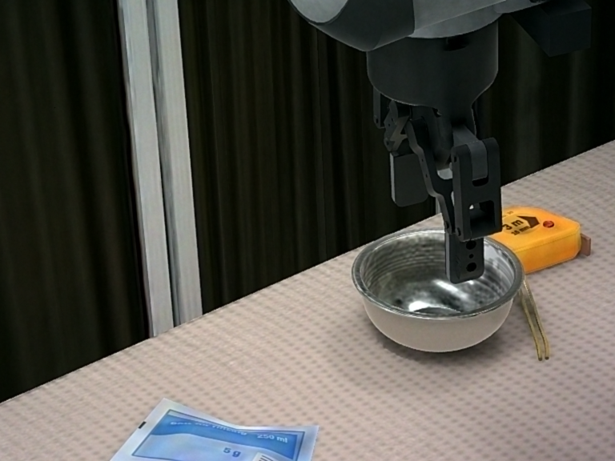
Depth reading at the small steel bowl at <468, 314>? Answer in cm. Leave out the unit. 145
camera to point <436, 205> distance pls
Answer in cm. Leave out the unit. 234
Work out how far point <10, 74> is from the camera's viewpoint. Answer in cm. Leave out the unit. 158
